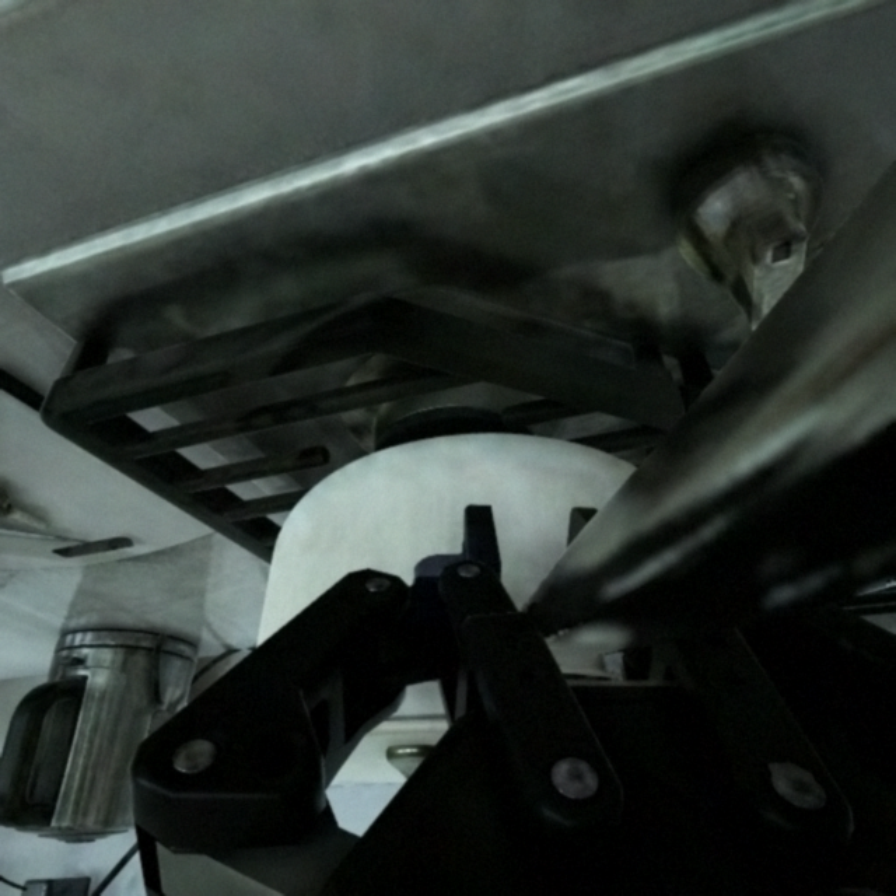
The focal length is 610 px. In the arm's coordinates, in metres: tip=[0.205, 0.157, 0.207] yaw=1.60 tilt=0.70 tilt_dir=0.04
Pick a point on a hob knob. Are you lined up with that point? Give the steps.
Hob knob: at (767, 224)
Going straight down, the gripper lands at: (502, 267)
Offset right in the image ≈ 0.066 m
Offset up in the image ≈ 0.052 m
Image right, in the arm's axes = (cos(yaw), sin(yaw)) = (cos(1.60), sin(1.60)) = (-0.029, 1.000)
Image up, in the arm's axes = (-sin(yaw), cos(yaw)) = (-1.000, -0.029)
Move = offset right × image right + offset up × image up = 0.066 × (-0.029, 1.000) + 0.052 × (-1.000, -0.029) = (-0.054, 0.064) m
Goal = tip + move = (0.205, 0.157) + (-0.054, 0.064) = (0.151, 0.221) m
Distance to move = √((-0.054)² + 0.064²) = 0.084 m
Lined up (within 0.02 m)? 0.084 ≥ 0.02, so no
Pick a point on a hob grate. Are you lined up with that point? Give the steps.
Hob grate: at (226, 359)
Going straight down, the gripper lands at: (502, 267)
Offset right in the image ≈ -0.100 m
Offset up in the image ≈ -0.013 m
Image right, in the arm's axes = (cos(yaw), sin(yaw)) = (cos(1.60), sin(1.60)) = (-0.029, 1.000)
Image up, in the arm's axes = (-sin(yaw), cos(yaw)) = (-1.000, -0.029)
Move = offset right × image right + offset up × image up = -0.100 × (-0.029, 1.000) + (-0.013) × (-1.000, -0.029) = (0.016, -0.100) m
Goal = tip + move = (0.205, 0.157) + (0.016, -0.100) = (0.221, 0.057) m
Distance to move = √(0.016² + (-0.100)²) = 0.101 m
Lined up (within 0.02 m)? 0.101 ≥ 0.02, so no
